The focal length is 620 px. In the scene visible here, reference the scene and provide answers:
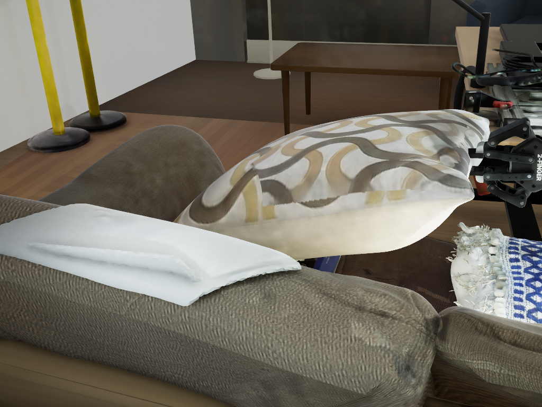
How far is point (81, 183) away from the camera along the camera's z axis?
1.182 meters

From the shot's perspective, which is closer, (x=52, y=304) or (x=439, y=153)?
(x=52, y=304)

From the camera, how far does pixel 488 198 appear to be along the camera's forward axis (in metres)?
2.448

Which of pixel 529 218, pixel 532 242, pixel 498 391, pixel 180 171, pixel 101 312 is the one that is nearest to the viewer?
pixel 498 391

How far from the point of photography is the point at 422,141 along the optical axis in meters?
0.902

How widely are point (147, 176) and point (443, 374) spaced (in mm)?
780

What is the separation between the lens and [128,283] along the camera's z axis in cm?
59.2

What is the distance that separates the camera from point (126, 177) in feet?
3.928

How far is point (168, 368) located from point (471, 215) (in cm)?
213.1

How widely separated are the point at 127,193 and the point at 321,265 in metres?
0.435

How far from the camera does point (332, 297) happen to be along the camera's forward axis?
57.0cm

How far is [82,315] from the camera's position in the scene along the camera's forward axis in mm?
616

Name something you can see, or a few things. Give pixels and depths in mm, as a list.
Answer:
- white cloth (95,235): 637 mm

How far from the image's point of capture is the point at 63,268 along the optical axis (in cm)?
61.7

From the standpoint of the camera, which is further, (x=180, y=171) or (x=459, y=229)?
(x=459, y=229)

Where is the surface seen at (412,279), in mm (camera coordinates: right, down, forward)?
(289, 154, 1268)

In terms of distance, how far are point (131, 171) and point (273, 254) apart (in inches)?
26.41

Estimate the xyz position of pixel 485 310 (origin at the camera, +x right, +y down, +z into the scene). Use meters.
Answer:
(0.346, 0.172, 1.002)
